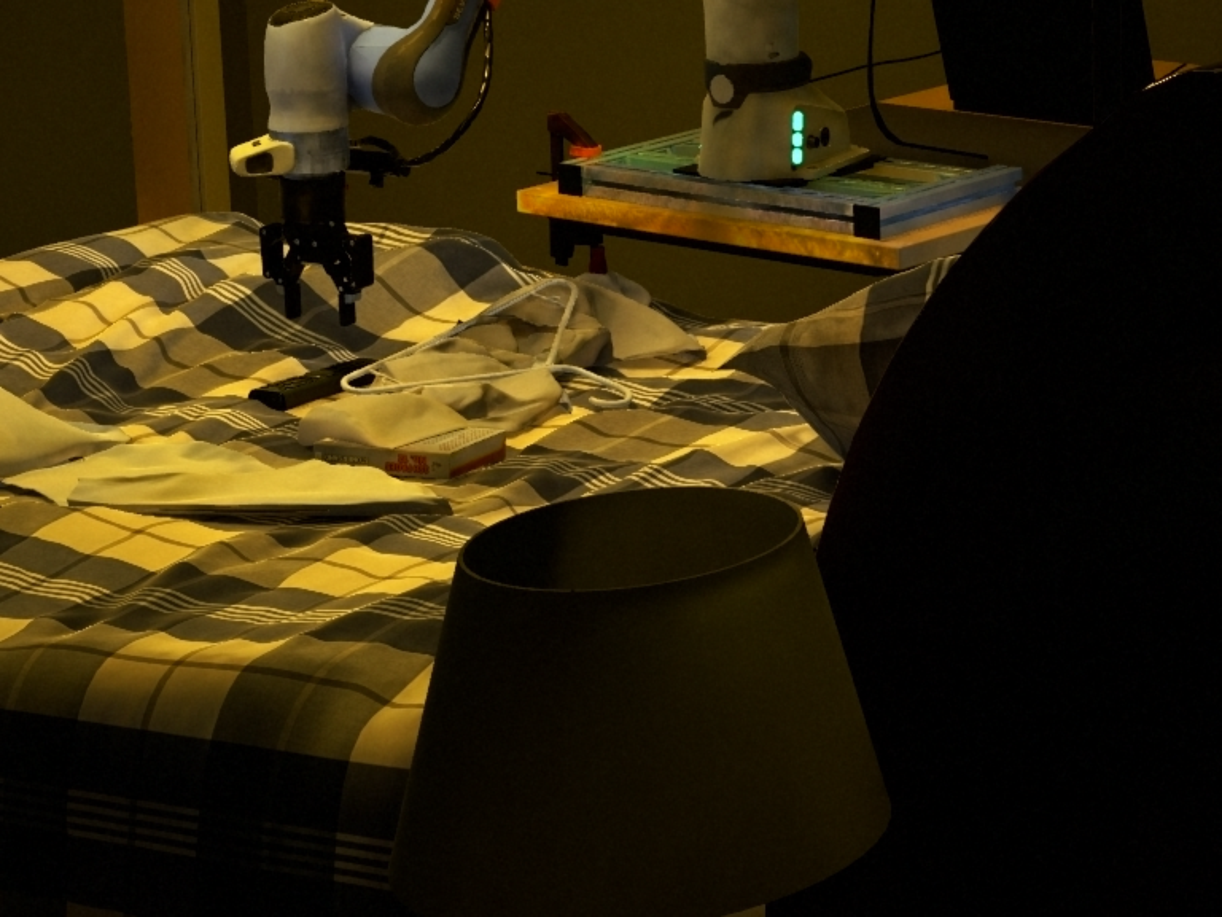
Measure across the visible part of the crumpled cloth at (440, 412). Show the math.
Real size ~ 30.2 cm
Edges: (297, 433), (567, 394)
Size in pixels = sqrt((567 - 297)**2 + (433 - 394)**2) = 273 px
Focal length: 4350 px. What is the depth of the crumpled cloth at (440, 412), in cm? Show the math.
Distance from the camera = focal length * real size / size in pixels = 4350 * 30.2 / 273 = 481.2 cm
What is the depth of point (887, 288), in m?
4.217
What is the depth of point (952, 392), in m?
2.947
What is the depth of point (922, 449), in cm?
297.5
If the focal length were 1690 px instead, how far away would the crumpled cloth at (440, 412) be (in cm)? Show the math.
Distance from the camera = focal length * real size / size in pixels = 1690 * 30.2 / 273 = 187.0 cm
